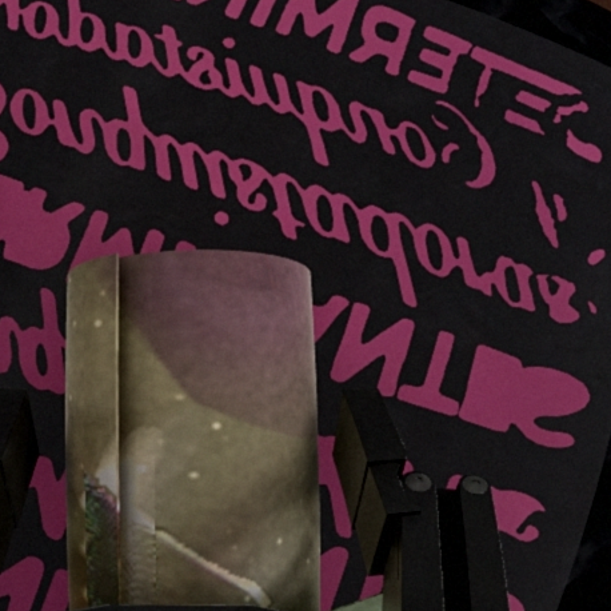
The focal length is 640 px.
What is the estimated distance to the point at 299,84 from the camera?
17.1cm

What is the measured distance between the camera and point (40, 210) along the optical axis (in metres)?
0.153

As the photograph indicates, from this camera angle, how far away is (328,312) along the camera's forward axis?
16.1 cm

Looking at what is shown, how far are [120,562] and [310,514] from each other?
0.035m

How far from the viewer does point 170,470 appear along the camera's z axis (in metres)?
0.102

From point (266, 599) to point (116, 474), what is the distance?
0.111ft

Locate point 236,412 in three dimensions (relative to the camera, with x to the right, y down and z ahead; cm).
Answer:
(-1.1, 1.8, 10.6)

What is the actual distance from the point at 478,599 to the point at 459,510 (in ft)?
0.063

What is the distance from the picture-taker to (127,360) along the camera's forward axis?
106 mm

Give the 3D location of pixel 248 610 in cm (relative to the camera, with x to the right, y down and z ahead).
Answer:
(-0.6, 3.9, 7.5)

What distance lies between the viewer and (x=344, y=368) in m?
0.159

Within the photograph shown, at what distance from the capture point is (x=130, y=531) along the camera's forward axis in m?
0.101

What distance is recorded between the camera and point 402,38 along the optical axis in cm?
18.0

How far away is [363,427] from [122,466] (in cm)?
4.4

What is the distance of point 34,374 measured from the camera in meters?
0.145

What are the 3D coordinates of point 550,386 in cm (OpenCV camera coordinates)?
(6.8, 2.3, 16.7)
